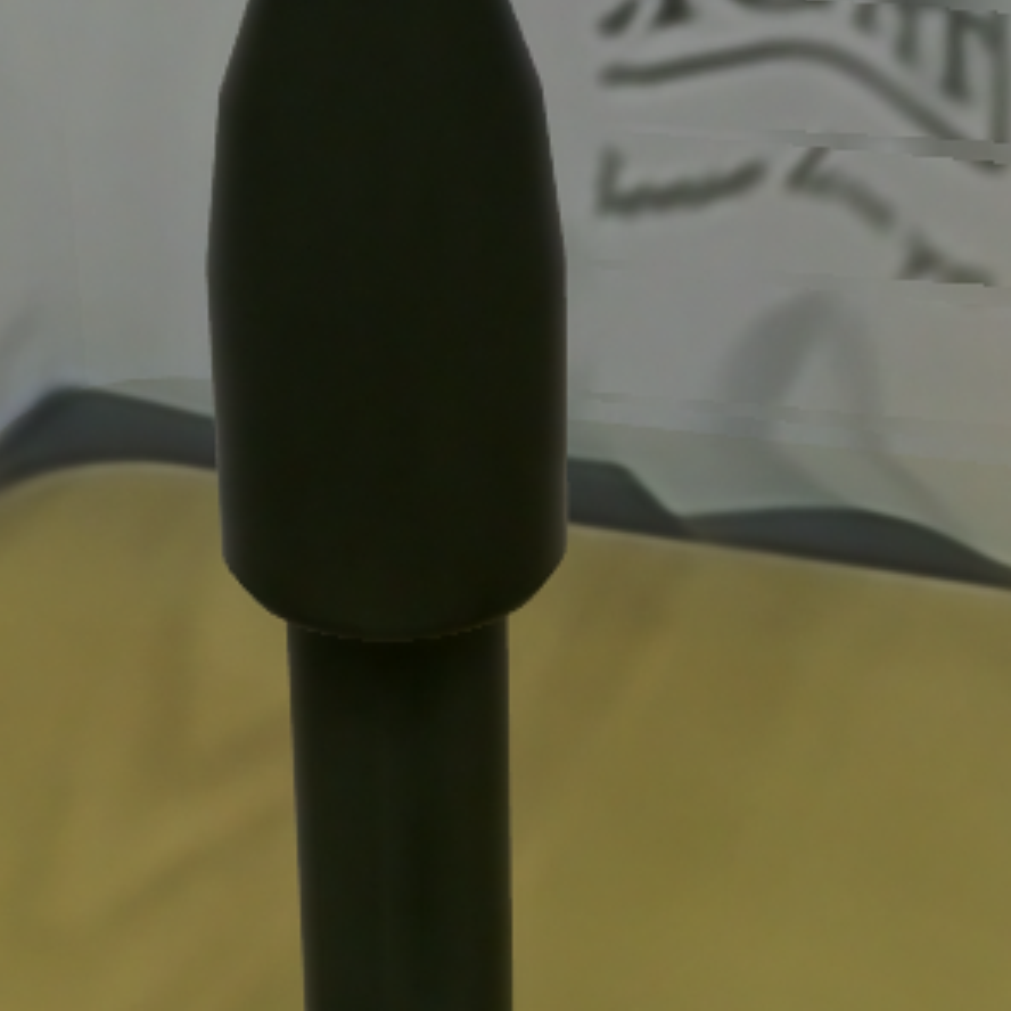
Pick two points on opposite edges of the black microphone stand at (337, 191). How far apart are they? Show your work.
Physical size ≈ 2.2 cm
Edges: (211, 191), (556, 191)
Size in the image = 556 - 211 = 345 px
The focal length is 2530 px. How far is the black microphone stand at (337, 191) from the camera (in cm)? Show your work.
Depth = focal length · physical size / size in the image = 2530 · 2.2 / 345 = 16.1 cm
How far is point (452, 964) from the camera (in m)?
0.181
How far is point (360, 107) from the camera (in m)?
0.156
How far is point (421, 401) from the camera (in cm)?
16.1
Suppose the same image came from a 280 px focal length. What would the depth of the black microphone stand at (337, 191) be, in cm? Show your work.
Depth = focal length · physical size / size in the image = 280 · 2.2 / 345 = 1.8 cm
